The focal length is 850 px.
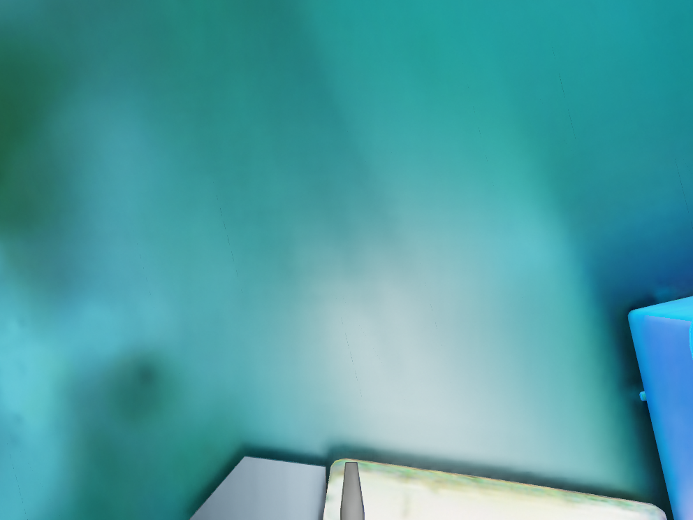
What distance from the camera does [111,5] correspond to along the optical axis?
0.648ft

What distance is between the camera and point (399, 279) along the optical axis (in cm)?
19.8

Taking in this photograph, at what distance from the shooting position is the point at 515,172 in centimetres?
19.7

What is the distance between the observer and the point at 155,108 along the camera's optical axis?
0.198 m

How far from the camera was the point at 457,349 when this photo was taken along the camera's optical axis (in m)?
0.198

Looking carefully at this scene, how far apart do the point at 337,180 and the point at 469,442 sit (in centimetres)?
6.8

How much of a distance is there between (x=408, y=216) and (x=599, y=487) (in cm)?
7.7

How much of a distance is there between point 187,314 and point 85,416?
3.4 cm

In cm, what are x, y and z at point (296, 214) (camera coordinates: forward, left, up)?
(19.8, 1.2, 1.1)

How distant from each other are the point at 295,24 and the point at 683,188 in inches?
3.83

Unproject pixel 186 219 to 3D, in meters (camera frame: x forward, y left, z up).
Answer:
(0.198, 0.037, 0.010)

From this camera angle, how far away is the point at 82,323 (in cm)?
19.9

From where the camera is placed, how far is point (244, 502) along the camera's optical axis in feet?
0.643

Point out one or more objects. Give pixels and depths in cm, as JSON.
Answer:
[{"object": "metal strip", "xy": [353, 516], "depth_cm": 10.7}]

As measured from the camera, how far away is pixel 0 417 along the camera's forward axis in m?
0.200
